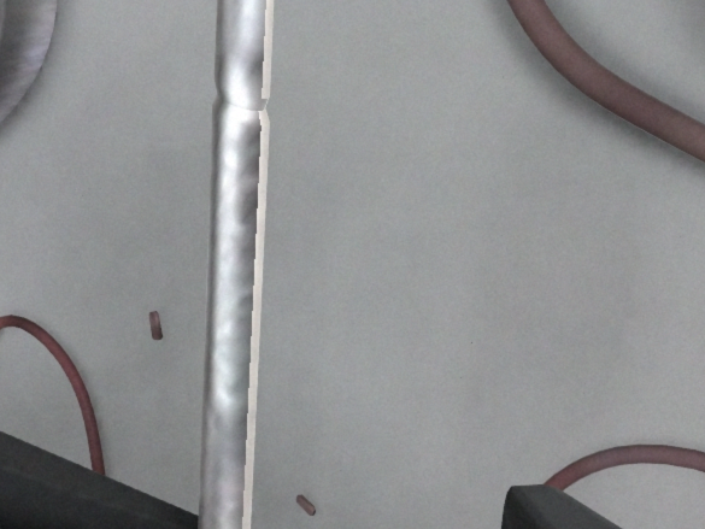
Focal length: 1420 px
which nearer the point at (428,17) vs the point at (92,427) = point at (428,17)
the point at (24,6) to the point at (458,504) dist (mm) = 140
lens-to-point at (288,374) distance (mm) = 286
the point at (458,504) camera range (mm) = 265
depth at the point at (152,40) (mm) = 295
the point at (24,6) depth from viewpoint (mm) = 303
